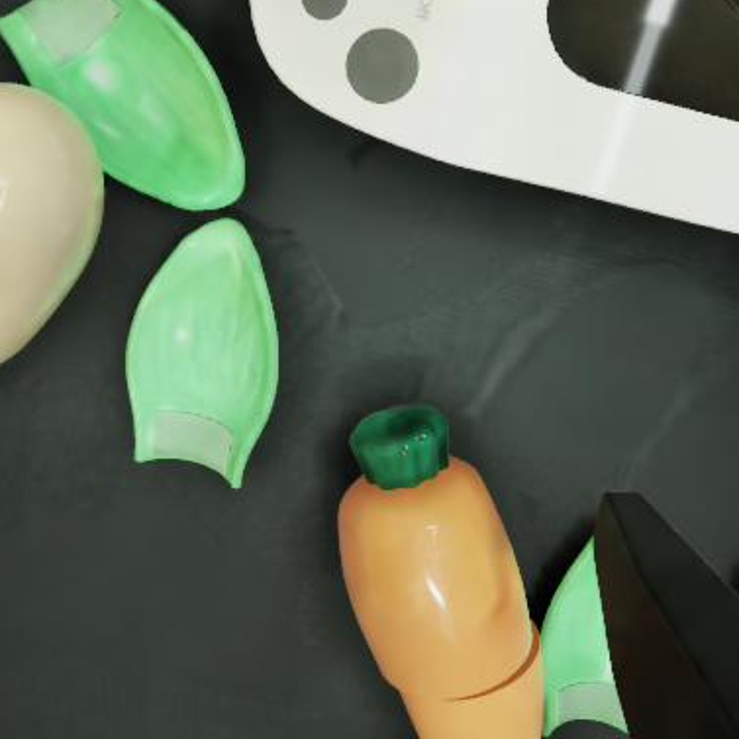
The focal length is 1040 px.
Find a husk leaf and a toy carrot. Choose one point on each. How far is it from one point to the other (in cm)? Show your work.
Husk leaf: pixel (185, 328), depth: about 22.8 cm
Toy carrot: pixel (445, 567), depth: about 20.7 cm
Gap in the image plane: about 7.2 cm
Depth gap = 22.8 - 20.7 = 2.1 cm
Distance = sqrt(gap in the image plane^2 + depth gap^2) = sqrt(7.2^2 + 2.1^2) = 7.5 cm
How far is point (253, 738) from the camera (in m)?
0.254
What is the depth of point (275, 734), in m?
0.255
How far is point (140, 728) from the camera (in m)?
0.252
